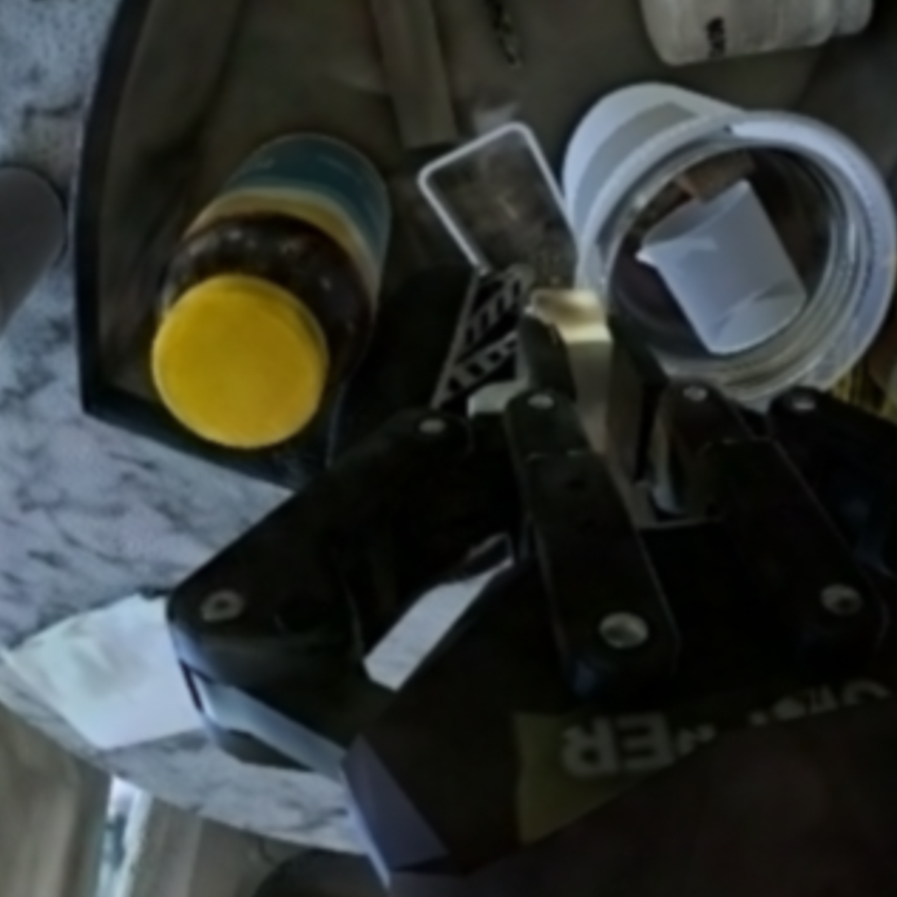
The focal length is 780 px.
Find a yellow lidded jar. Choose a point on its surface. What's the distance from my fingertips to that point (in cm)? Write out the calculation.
Where the fingertips would meet: at (570, 354), depth ≈ 17.3 cm
Yellow lidded jar: at (302, 183), depth ≈ 28.3 cm
Ahead = object depth - fingertip depth = 28.3 - 17.3 = 11.0 cm
Right of the fingertips ≈ -8.2 cm
Down from the fingertips ≈ -6.7 cm
Total distance = sqrt(ahead^2 + right^2 + down^2) = sqrt(11.0^2 + (-8.2)^2 + (-6.7)^2) = 15.3 cm
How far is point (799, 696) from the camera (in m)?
0.071
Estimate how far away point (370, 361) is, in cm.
27.7
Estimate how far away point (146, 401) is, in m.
0.312
